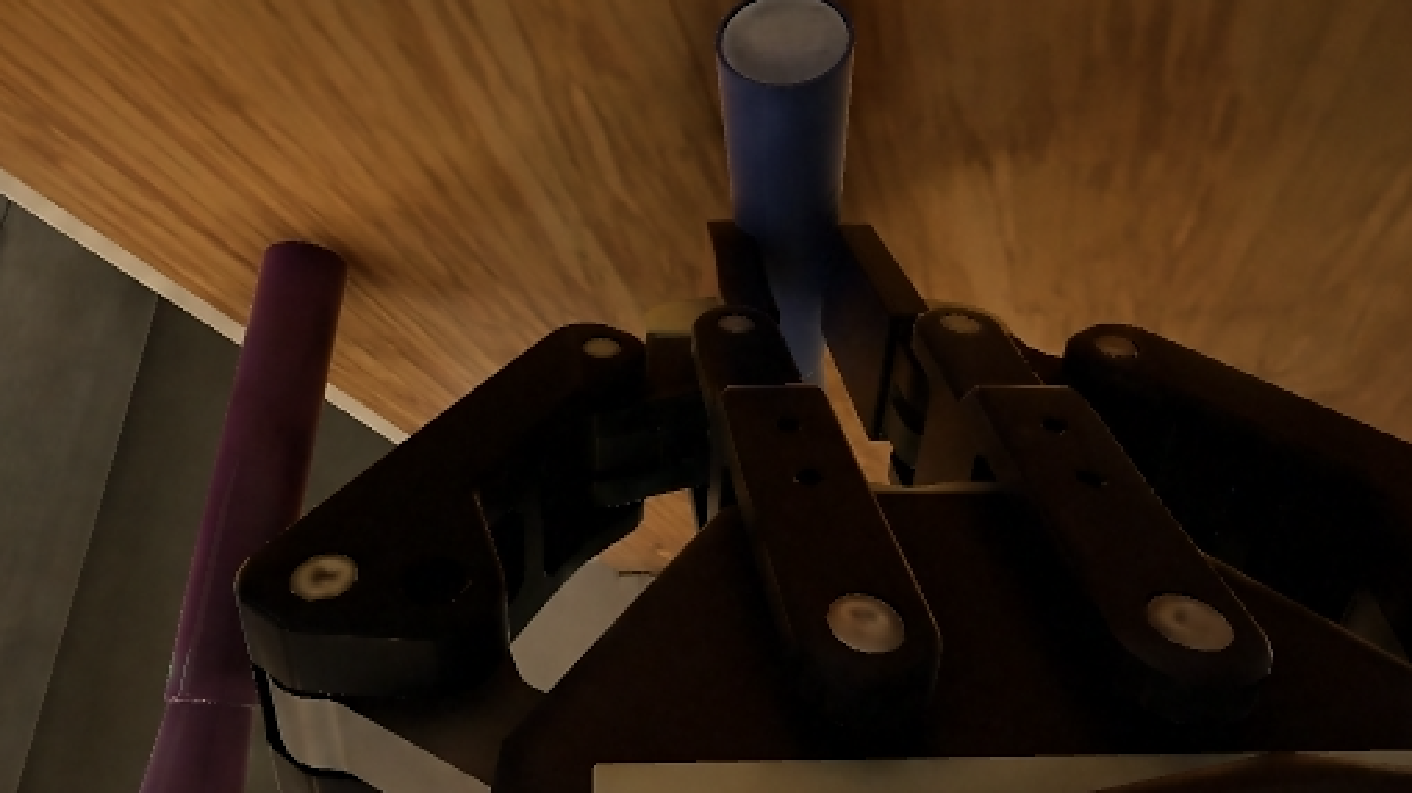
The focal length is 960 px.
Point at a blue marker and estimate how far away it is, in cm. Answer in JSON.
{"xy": [797, 140], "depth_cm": 13.3}
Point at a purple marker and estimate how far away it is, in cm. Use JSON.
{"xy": [295, 295], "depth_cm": 19.9}
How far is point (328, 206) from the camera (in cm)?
19.3
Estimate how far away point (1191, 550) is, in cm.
8.2
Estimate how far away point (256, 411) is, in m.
0.188
